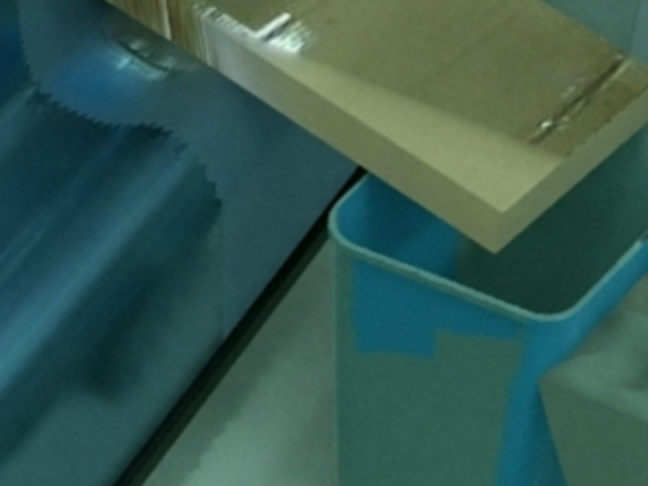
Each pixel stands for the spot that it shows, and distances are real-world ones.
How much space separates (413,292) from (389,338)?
6.5 centimetres

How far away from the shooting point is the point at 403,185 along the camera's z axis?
4.498ft

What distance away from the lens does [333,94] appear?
1.380 metres

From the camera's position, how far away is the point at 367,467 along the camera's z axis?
1543 mm

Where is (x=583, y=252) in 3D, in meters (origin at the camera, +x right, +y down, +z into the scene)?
(0.216, 0.009, 1.572)

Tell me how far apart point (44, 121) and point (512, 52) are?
14.25 inches

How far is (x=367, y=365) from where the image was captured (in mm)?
1443

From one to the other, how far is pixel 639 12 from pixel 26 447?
84.1 cm

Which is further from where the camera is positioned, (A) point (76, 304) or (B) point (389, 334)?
(B) point (389, 334)

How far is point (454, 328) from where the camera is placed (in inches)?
53.56

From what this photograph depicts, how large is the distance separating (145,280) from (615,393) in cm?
34.9

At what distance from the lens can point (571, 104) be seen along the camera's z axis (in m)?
1.387

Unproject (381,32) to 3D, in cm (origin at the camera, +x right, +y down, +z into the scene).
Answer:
(4.3, -16.0, 142.9)

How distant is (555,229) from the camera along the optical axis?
157.0 centimetres

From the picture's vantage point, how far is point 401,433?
148.7 cm
